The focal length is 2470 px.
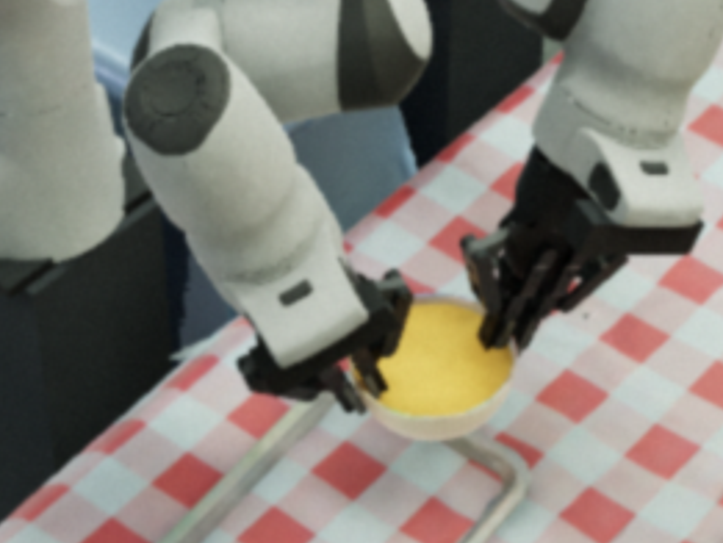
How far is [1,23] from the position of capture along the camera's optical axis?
5.764 feet

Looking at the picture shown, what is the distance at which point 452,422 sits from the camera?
5.504 ft

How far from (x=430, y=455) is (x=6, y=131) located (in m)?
0.40

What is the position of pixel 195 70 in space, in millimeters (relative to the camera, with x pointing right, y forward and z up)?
(-98, 1445, 118)

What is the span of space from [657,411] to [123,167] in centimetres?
48.1

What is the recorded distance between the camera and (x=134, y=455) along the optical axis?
70.17 inches

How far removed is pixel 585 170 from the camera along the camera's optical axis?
159.2 centimetres

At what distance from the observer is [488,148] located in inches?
79.04

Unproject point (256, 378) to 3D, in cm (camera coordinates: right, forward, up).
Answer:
(-7.0, 163.3, -7.1)

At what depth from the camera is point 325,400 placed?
5.948 feet

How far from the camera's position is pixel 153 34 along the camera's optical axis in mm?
1526

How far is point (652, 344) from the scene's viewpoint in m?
1.86

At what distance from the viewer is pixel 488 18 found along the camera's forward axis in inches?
88.12

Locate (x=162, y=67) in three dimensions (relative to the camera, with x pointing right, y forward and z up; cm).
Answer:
(-11.8, 145.4, 12.0)
